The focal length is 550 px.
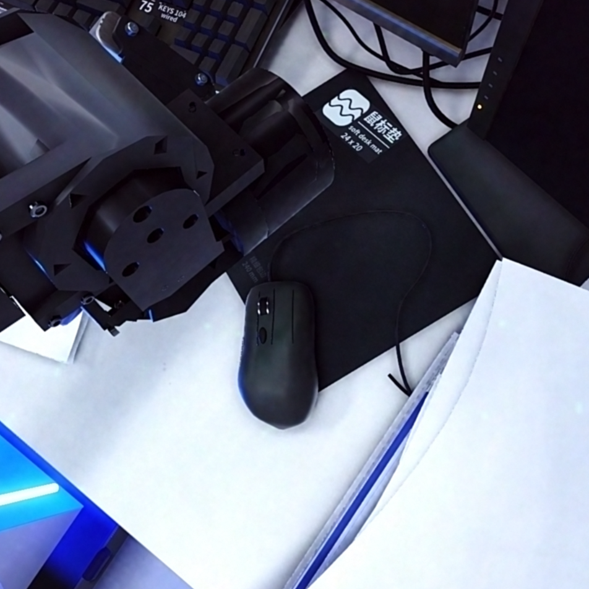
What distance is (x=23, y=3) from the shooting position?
54.9 cm

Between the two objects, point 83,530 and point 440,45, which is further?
point 83,530

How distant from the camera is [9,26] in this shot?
0.154 metres

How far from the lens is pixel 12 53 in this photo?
14.4cm

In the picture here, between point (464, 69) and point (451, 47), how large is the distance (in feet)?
0.553

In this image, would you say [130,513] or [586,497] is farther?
[130,513]

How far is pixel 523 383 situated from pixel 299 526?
22.7cm

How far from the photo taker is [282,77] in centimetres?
53.1

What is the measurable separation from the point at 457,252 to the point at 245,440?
0.797ft

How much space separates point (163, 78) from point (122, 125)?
18.2cm

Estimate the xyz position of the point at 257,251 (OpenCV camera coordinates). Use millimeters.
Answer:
(-34, -39, 498)

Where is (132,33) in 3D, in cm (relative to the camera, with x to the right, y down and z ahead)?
(-8.6, -13.8, 28.8)

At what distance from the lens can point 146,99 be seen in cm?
15.2

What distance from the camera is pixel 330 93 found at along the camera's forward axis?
0.517 metres

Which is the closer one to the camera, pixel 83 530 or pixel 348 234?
pixel 348 234

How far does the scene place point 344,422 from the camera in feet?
1.513

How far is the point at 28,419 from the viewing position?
502 mm

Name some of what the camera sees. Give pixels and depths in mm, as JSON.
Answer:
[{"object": "mouse", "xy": [271, 342], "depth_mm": 436}]
